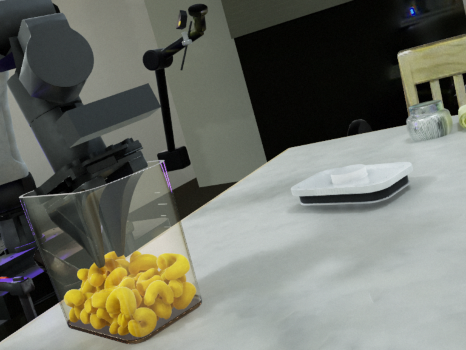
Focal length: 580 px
Prompt: What is the depth value of the clear container near column 113, row 295? Use millimetres.
Response: around 526 millimeters

Prompt: Tell me the width of the round container near column 434, row 127 in the real world. Use millimetres.
Response: around 47 millimeters

Prompt: Please tell me how long the round container near column 434, row 127 is. Use millimetres.
Response: around 82 millimeters

Prompt: The clear container near column 113, row 295 to the white rectangular container lid near column 358, row 180, how far? Use millimetres.
Response: around 396 millimeters

Prompt: From the camera, how far is the round container near column 434, row 127? Use millimetres.
Response: around 1050 millimeters

